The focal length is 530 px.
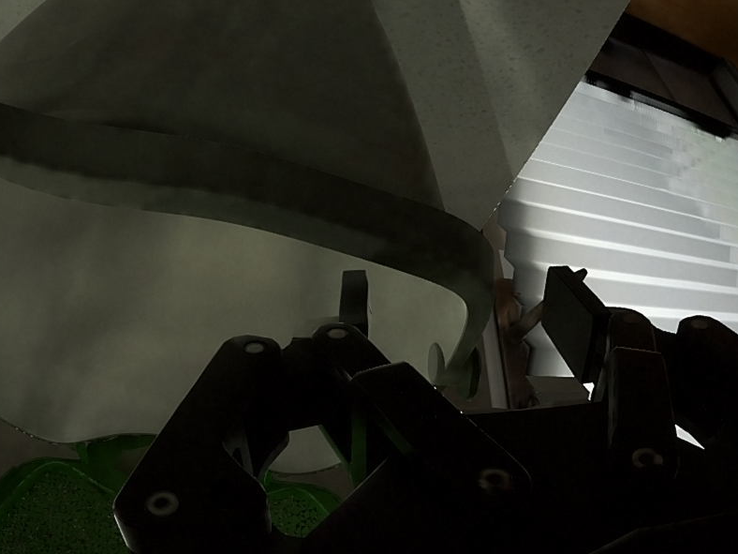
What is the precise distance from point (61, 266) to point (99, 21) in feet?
0.573

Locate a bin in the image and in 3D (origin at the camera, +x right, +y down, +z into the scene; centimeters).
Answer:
(269, 135), at (-3.2, -4.5, 16.5)

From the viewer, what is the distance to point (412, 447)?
0.267 ft

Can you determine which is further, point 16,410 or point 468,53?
point 468,53

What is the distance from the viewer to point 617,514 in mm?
71

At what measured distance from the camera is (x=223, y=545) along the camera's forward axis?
0.071 m

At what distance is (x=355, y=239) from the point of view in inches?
5.96

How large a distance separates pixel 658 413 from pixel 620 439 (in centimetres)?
1.1

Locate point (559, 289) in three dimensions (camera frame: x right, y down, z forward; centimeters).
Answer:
(5.7, 0.4, 15.4)

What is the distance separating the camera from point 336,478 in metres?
0.392

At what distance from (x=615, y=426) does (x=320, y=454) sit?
22.0 centimetres

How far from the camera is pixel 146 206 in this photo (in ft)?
0.425

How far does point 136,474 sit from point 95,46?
16.2 centimetres

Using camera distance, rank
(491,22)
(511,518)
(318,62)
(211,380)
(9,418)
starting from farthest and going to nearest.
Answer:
(491,22) > (9,418) > (318,62) > (211,380) > (511,518)

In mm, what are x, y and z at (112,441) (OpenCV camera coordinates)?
(-146, 97, 273)

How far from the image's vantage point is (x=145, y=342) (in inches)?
11.54

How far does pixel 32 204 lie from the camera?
0.924 feet

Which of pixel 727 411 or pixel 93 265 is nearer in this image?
pixel 727 411
